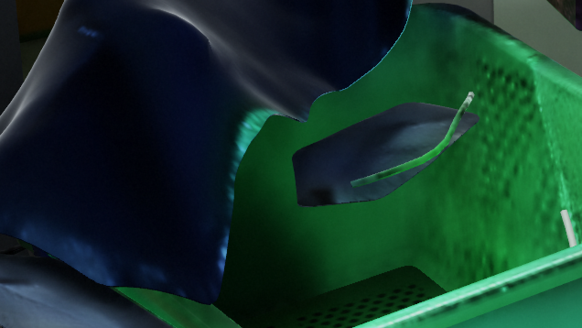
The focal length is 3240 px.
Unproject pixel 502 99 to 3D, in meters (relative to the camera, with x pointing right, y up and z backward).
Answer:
(0.132, 0.040, -2.024)

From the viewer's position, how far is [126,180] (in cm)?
176.2

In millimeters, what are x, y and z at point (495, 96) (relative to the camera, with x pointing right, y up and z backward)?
(128, 42, -2032)

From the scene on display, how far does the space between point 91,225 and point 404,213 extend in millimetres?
410

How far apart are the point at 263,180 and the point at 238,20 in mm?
180

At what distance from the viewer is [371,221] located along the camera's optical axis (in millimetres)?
2100

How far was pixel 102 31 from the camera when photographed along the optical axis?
1.83m

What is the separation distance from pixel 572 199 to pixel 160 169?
0.979ft

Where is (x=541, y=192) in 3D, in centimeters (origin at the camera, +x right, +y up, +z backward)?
(15.2, -1.7, -197.8)

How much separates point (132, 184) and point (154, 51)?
0.293ft

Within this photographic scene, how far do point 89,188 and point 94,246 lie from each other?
0.04 metres

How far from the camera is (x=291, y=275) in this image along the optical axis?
2.08m

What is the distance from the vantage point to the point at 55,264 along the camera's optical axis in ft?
5.76

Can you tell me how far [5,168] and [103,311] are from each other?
10.8 centimetres

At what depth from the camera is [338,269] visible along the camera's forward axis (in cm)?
209.3

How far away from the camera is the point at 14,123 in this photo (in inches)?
71.07

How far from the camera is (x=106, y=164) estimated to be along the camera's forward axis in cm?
176.4

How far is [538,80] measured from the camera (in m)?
1.99
